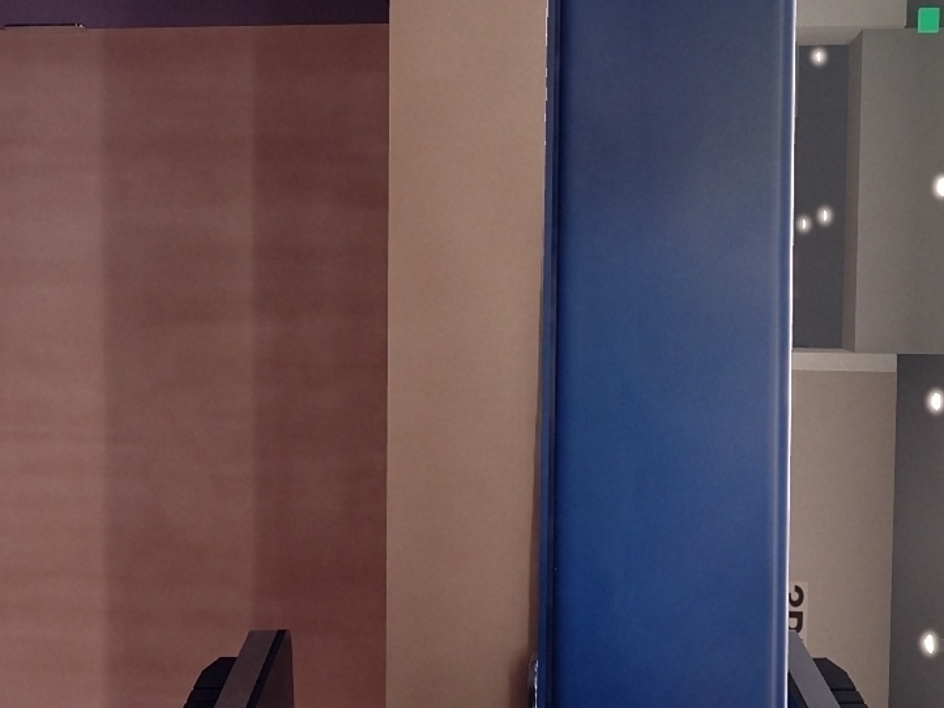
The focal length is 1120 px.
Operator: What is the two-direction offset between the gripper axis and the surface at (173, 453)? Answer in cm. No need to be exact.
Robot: 18 centimetres to the left, 9 centimetres down.
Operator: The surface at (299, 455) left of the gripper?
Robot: Yes.
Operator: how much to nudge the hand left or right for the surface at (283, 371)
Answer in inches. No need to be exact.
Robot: 5 inches to the left.
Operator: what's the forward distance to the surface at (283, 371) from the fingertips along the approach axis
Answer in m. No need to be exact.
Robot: 0.39 metres.
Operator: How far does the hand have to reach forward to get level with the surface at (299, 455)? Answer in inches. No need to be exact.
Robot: 15 inches.
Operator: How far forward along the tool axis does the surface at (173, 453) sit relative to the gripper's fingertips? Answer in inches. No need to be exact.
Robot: 15 inches.
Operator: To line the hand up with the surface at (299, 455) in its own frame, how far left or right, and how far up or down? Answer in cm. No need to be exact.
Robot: 11 centimetres to the left, 9 centimetres down.
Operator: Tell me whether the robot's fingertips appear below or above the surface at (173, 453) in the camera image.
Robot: Below.
